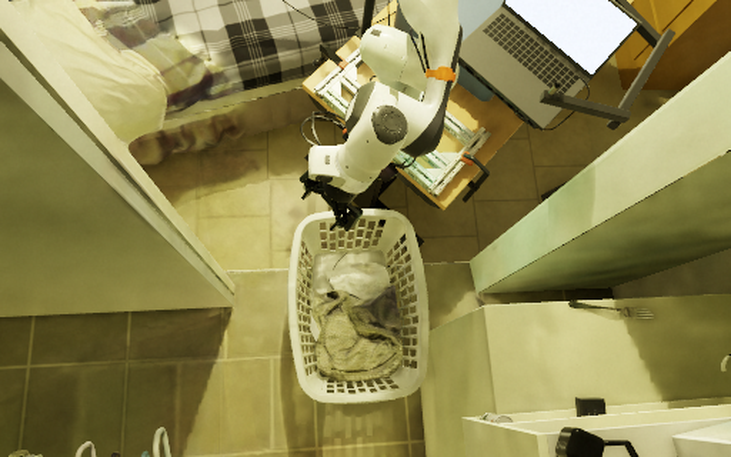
spatial distance the dark cloth at (377,307) to the clothes hangers at (166,440):
3.5 feet.
which nearer the towel at (364,349) vs the spot at pixel (430,213):
The towel at (364,349).
dist the white cloth at (369,280) to the spot at pixel (390,190):
2.2 feet.
the dark cloth at (377,307) depth (from camera):
6.1 feet.
greater camera distance (the white laundry basket at (317,282), the clothes hangers at (166,440)):
The white laundry basket.
depth to the spot at pixel (544,447):
2.3 feet.
